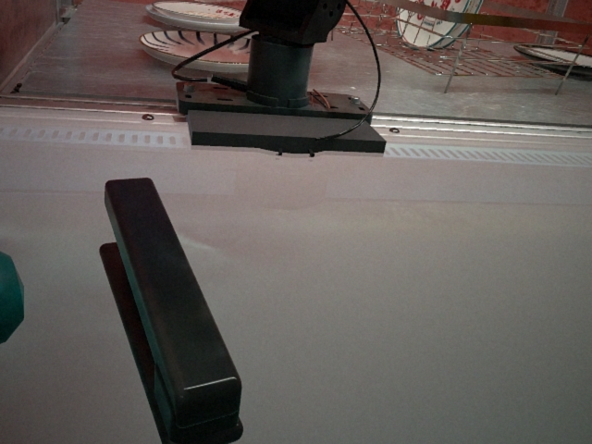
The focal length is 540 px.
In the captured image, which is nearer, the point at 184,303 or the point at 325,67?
the point at 184,303

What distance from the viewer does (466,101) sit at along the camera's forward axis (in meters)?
0.773

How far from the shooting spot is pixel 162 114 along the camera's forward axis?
0.550m

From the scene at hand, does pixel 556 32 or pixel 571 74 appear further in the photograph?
pixel 556 32

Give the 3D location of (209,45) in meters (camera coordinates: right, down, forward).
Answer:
(-0.132, -0.268, 0.826)

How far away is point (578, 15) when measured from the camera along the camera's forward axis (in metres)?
1.372

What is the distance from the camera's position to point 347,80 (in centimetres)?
79.1

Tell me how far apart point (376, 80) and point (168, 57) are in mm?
310

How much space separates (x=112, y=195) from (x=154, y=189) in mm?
21

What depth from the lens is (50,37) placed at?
1009 mm

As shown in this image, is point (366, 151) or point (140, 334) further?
point (366, 151)

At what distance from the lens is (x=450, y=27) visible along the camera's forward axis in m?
0.950

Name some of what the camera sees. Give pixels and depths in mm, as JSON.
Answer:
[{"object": "black stapler", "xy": [178, 343], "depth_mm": 198}, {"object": "wire dish rack", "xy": [573, 27], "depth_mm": 812}]

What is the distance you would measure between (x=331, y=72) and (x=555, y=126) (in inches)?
12.77

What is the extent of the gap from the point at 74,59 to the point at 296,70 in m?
0.330

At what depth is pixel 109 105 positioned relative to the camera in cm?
54.9

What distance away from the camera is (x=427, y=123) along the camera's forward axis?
0.647m

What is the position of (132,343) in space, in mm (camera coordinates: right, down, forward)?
(-71, 53, 236)
